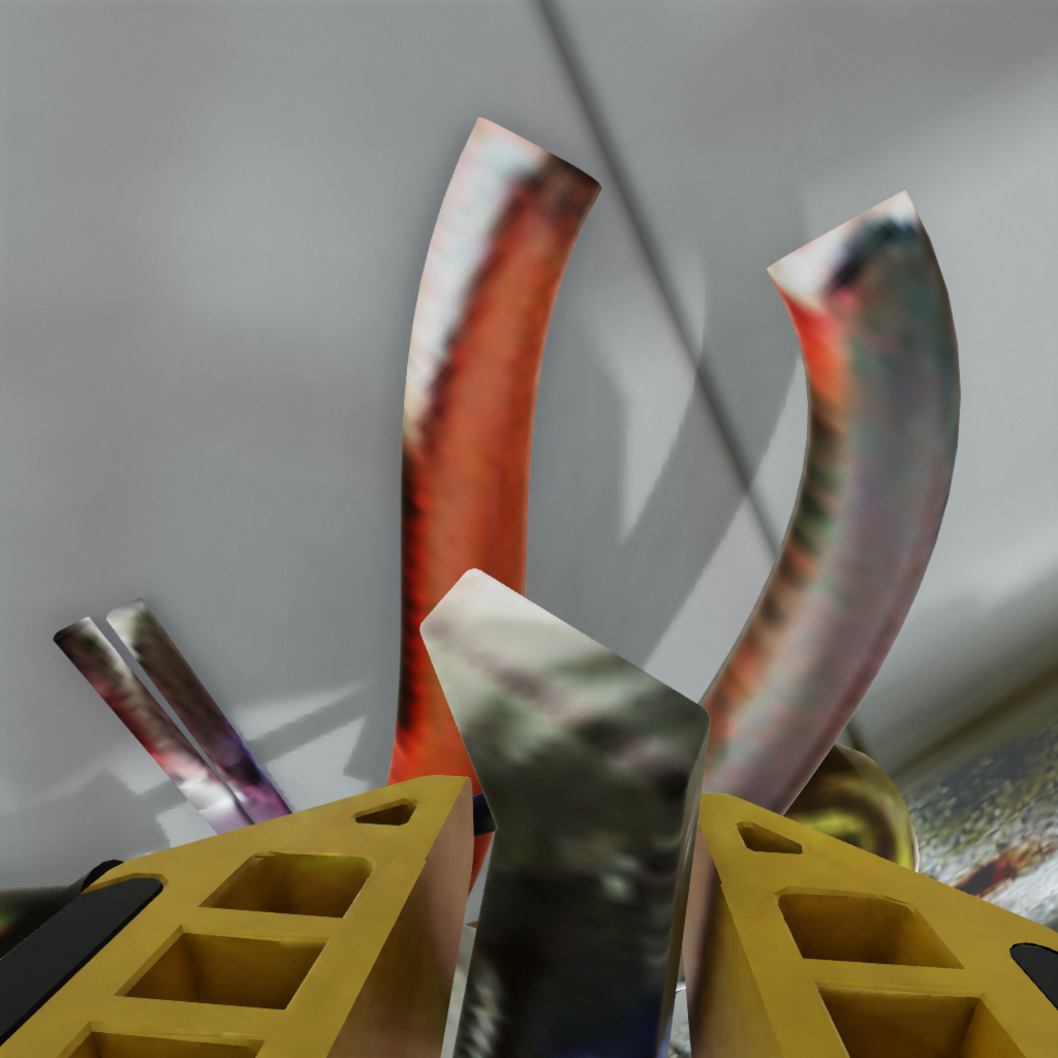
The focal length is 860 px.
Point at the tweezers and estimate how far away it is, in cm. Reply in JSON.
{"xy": [104, 660], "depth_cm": 13.9}
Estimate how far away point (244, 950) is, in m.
0.06
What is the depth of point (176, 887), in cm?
6.9
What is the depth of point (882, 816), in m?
0.17
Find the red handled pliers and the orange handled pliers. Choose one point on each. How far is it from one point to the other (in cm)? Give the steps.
Red handled pliers: at (624, 799), depth ≈ 6.6 cm
Orange handled pliers: at (864, 488), depth ≈ 11.4 cm
Offset in the image plane ≈ 4.5 cm
Depth offset = 11.4 − 6.6 = 4.8 cm
Straight-line distance = √(offset in the image plane² + depth offset²) = √(4.5² + 4.8²) = 6.6 cm
